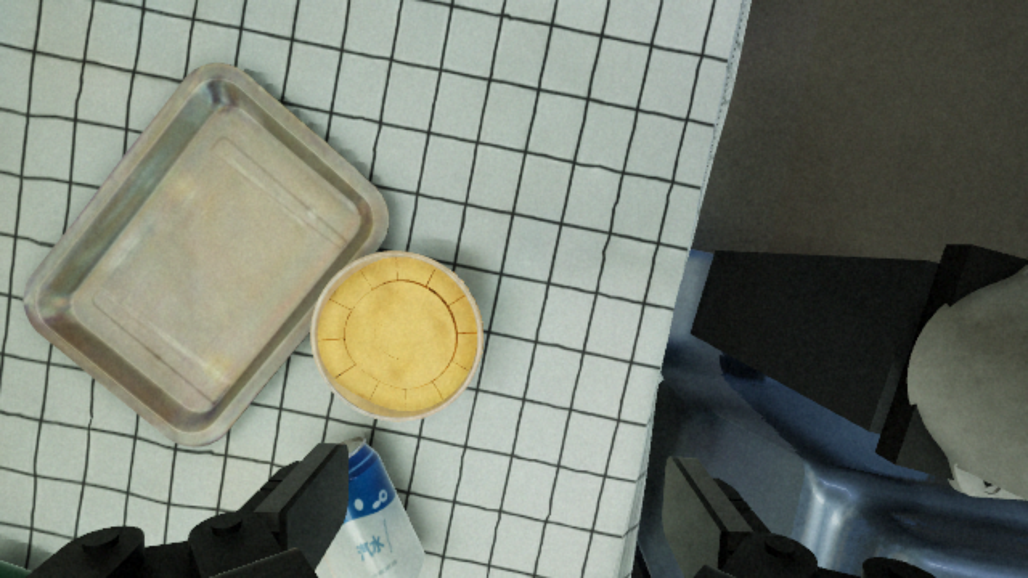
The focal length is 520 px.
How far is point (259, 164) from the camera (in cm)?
39.3
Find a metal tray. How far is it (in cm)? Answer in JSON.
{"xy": [153, 272], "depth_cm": 40.2}
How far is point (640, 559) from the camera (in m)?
0.821
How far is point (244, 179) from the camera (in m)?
0.395
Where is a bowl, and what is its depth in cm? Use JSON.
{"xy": [386, 413], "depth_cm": 36.1}
